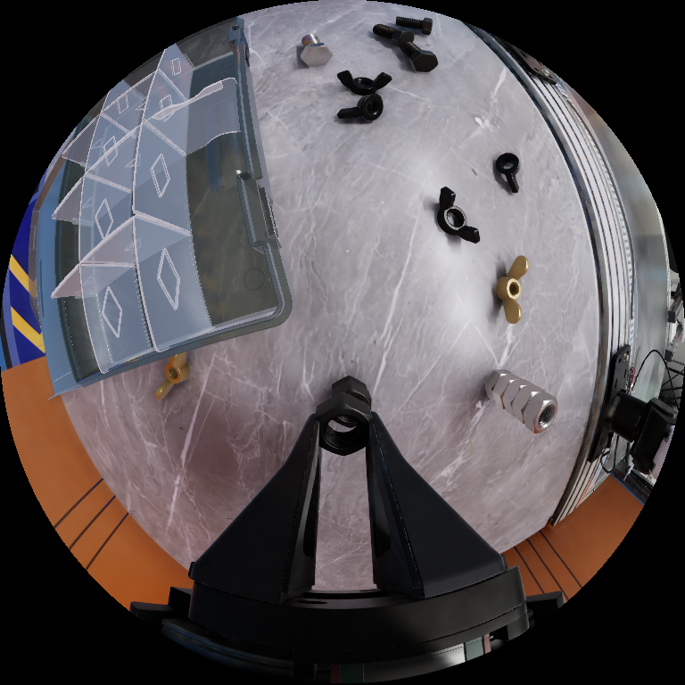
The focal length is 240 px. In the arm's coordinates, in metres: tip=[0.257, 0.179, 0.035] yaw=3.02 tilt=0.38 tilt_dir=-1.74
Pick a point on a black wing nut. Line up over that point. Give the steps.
Black wing nut: at (342, 75)
Spot straight below the gripper: (341, 395)
Error right in the image ≈ 0.002 m
Error up in the image ≈ 0.228 m
Image right, in the arm's axes = (cos(yaw), sin(yaw)) = (cos(3.02), sin(3.02)) = (-0.993, 0.121)
Image up, in the arm's axes = (-sin(yaw), cos(yaw)) = (-0.121, -0.993)
Move = error right × image right + error up × image up = 0.002 × (-0.993, 0.121) + 0.228 × (-0.121, -0.993) = (-0.030, -0.226) m
Goal = tip + move = (0.257, 0.179) + (-0.030, -0.226) = (0.227, -0.047) m
Length of the move = √((-0.030)² + (-0.226)²) = 0.228 m
Lined up already (within 0.02 m)? 0.228 ≥ 0.02, so no
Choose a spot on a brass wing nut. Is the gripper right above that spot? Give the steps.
Brass wing nut: at (178, 367)
Spot straight below the gripper: (341, 395)
Error right in the image ≈ -0.113 m
Error up in the image ≈ 0.010 m
Image right, in the arm's axes = (cos(yaw), sin(yaw)) = (cos(3.02), sin(3.02)) = (-0.993, 0.121)
Image up, in the arm's axes = (-sin(yaw), cos(yaw)) = (-0.121, -0.993)
Move = error right × image right + error up × image up = -0.113 × (-0.993, 0.121) + 0.010 × (-0.121, -0.993) = (0.111, -0.024) m
Goal = tip + move = (0.257, 0.179) + (0.111, -0.024) = (0.368, 0.155) m
Length of the move = √(0.111² + (-0.024)²) = 0.114 m
Lined up (within 0.02 m)? 0.114 ≥ 0.02, so no
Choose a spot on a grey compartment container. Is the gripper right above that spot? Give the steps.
Grey compartment container: at (188, 161)
Spot straight below the gripper: (341, 395)
Error right in the image ≈ -0.114 m
Error up in the image ≈ 0.166 m
Image right, in the arm's axes = (cos(yaw), sin(yaw)) = (cos(3.02), sin(3.02)) = (-0.993, 0.121)
Image up, in the arm's axes = (-sin(yaw), cos(yaw)) = (-0.121, -0.993)
Move = error right × image right + error up × image up = -0.114 × (-0.993, 0.121) + 0.166 × (-0.121, -0.993) = (0.093, -0.179) m
Goal = tip + move = (0.257, 0.179) + (0.093, -0.179) = (0.350, 0.000) m
Length of the move = √(0.093² + (-0.179)²) = 0.202 m
Lined up (within 0.02 m)? 0.202 ≥ 0.02, so no
